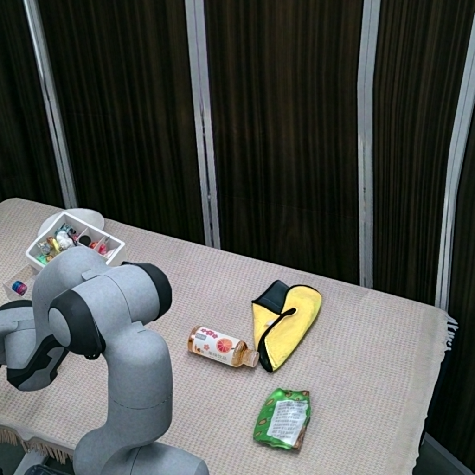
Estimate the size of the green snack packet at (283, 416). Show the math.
Real span ≈ 11.1 cm
Endpoints: (261, 409), (306, 423)
Span in the image = √((306 − 261)² + (423 − 409)²) = 47 px
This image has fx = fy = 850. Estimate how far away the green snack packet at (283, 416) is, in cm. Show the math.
Distance from the camera = focal length × real span / span in the image = 850 × 11.1 / 47 = 200.7 cm
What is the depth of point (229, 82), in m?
2.468
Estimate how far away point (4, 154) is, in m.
2.701
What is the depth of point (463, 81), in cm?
176.8
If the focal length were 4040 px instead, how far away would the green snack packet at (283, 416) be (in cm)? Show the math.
Distance from the camera = focal length × real span / span in the image = 4040 × 11.1 / 47 = 954.1 cm
